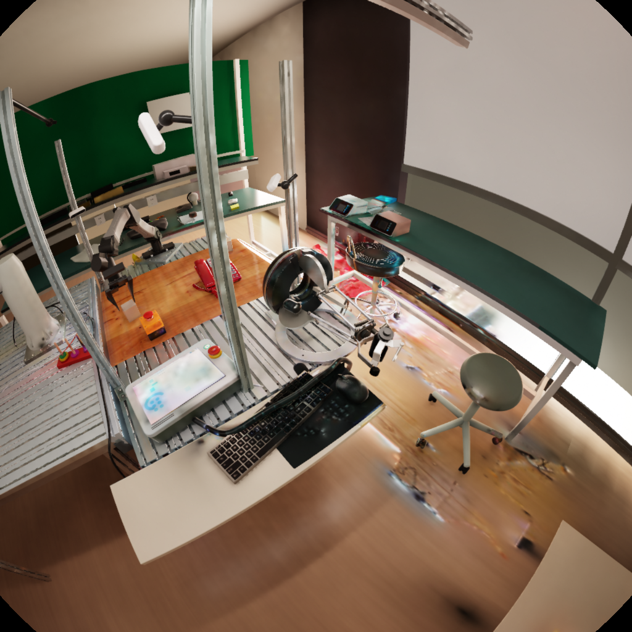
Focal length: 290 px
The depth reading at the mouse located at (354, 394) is 75 cm.
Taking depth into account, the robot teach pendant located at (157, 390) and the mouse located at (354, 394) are 55 cm apart.
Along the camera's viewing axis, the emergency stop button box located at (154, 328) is 93 cm out.
